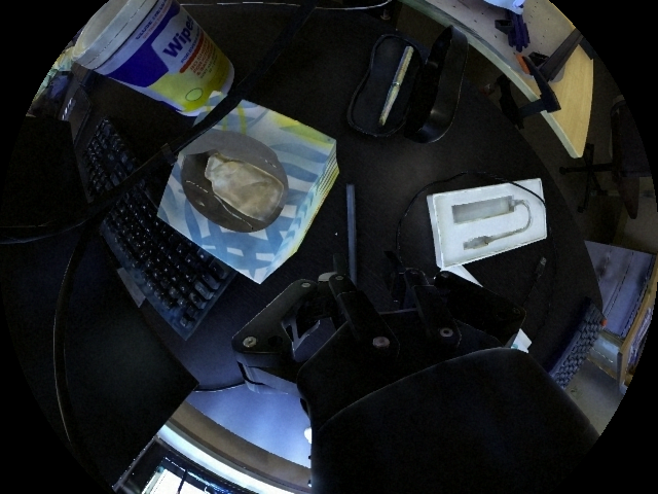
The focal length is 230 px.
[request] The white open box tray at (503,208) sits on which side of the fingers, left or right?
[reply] right
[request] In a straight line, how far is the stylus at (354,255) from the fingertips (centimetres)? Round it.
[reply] approximately 10 centimetres
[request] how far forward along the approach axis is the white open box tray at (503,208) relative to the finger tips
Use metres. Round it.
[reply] approximately 0.09 metres
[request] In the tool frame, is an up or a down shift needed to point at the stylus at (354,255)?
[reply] down
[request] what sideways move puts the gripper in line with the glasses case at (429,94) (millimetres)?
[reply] right 104 millimetres
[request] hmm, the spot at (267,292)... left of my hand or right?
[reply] left
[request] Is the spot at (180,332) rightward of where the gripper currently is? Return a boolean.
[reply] false
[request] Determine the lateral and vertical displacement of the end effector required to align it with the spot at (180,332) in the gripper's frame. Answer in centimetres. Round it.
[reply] left 25 centimetres, down 14 centimetres
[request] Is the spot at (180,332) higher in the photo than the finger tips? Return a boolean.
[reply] false
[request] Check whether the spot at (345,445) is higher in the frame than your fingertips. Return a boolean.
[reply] false
